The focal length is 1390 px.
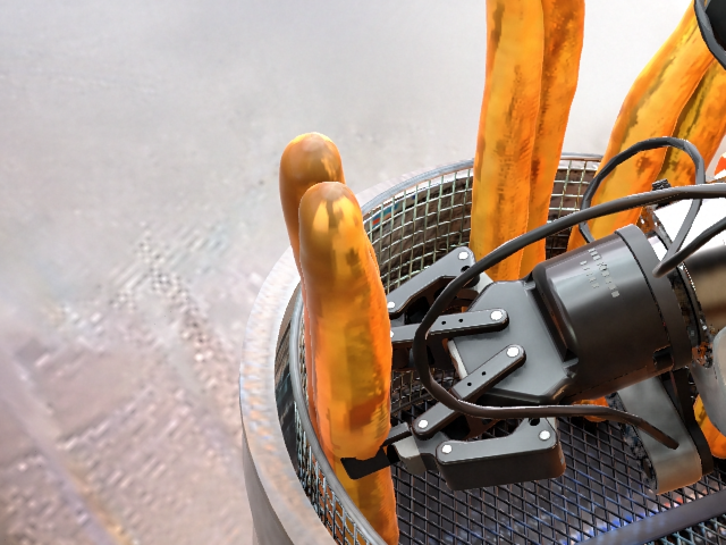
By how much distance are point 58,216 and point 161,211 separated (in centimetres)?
15.5

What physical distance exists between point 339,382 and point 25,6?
200.1 cm

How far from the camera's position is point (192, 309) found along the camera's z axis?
6.470 ft

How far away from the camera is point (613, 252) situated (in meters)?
0.683

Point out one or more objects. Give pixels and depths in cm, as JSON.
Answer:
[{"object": "fried dough stick", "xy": [335, 354], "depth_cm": 63.1}, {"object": "wire mesh draining basket", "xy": [639, 528], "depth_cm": 92.1}]

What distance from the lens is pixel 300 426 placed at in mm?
724

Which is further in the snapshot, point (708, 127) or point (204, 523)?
point (204, 523)

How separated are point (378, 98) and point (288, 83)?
15.9 centimetres

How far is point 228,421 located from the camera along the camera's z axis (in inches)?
71.92

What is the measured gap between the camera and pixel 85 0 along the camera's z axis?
2521 millimetres

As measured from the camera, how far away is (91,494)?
1.705 m

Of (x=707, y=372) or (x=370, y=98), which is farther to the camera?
(x=370, y=98)

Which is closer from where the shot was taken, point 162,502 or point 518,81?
point 518,81

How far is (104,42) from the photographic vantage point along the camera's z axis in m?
2.431

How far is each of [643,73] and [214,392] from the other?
1090 mm

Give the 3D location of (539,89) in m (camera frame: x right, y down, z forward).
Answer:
(0.107, -0.111, 0.843)

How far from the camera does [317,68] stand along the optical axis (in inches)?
97.38

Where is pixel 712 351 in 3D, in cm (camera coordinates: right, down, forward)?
(17.0, 3.8, 67.3)
